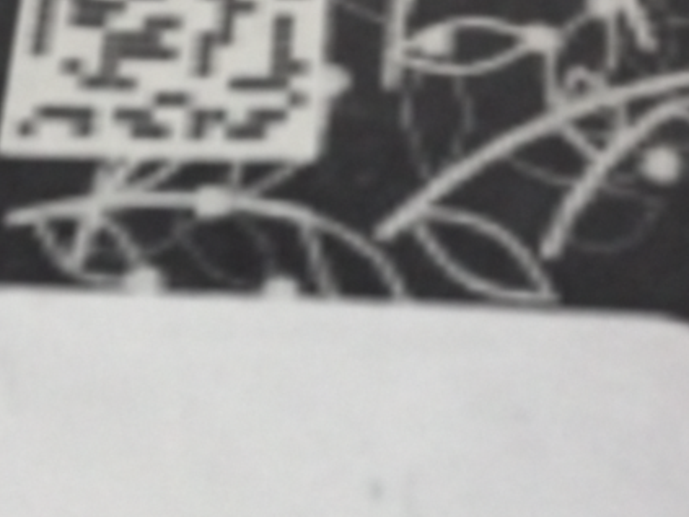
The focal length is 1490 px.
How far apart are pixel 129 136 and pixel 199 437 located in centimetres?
1.4

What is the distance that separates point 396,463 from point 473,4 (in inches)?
0.85

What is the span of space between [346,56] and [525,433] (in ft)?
0.061

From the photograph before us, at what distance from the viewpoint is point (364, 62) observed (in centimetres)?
6.8

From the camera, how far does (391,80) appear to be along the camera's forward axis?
0.067 m

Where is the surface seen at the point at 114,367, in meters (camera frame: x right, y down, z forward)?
(-0.010, 0.005, 0.064)

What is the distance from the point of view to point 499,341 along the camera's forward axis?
0.211ft

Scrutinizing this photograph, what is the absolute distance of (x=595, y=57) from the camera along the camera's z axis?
68 mm

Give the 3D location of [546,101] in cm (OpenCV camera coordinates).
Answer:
(0.9, -0.7, 6.7)

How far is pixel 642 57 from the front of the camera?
0.223 ft

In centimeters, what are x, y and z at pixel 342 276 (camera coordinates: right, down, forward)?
(0.0, 0.1, 6.4)

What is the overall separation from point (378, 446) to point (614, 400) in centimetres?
1.0

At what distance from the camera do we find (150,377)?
0.064 m

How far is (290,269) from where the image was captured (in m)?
0.064

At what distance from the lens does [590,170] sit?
0.217 feet

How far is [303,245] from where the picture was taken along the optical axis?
0.212 feet

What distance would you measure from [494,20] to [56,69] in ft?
0.067
